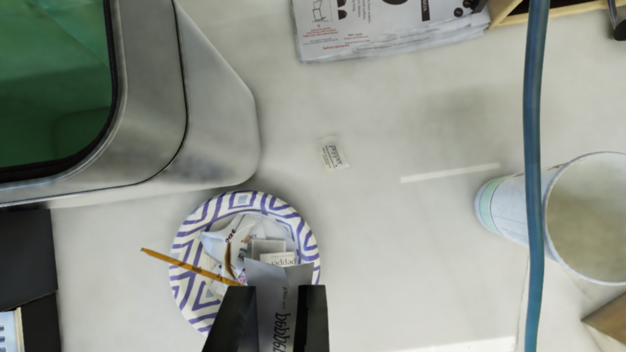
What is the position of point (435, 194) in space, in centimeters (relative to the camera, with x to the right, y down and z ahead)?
(13.3, 2.0, 30.5)

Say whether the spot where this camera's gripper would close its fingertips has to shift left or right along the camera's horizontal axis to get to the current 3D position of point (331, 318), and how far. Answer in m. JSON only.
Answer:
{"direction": "right", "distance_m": 0.030}

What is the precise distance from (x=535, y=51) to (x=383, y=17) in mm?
196

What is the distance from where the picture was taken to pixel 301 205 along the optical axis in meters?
0.311

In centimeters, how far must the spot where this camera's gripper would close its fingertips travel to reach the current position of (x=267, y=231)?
23.5

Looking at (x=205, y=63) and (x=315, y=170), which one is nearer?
(x=205, y=63)

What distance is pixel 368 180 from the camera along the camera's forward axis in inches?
12.15

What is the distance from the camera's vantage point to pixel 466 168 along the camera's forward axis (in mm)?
304

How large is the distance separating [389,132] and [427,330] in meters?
0.216

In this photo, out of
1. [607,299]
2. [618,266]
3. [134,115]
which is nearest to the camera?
[134,115]

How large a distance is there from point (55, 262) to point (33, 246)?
0.106 ft

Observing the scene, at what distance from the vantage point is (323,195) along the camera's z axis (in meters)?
0.310

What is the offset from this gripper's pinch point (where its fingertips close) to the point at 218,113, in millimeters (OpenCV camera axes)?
(-56, -82, 116)

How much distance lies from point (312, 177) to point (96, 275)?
0.267m

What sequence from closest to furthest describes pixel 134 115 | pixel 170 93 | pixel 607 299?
pixel 134 115, pixel 170 93, pixel 607 299

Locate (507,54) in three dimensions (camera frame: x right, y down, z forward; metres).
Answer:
(0.211, -0.132, 0.307)

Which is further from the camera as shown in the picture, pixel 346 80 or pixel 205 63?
pixel 346 80

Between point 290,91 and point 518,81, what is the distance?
9.76 inches

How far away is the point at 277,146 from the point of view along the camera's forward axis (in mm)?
314

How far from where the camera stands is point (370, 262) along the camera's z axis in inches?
12.02

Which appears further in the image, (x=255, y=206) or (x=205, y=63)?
(x=255, y=206)

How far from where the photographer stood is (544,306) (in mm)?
295

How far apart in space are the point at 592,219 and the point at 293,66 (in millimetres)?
313

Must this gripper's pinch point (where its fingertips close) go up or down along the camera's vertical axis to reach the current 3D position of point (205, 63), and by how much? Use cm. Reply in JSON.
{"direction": "up", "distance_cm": 11.2}

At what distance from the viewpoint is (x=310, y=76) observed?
1.035 ft

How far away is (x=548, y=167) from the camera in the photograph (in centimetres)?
21.8

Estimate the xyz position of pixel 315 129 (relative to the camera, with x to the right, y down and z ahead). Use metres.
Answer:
(0.003, -0.052, 0.313)
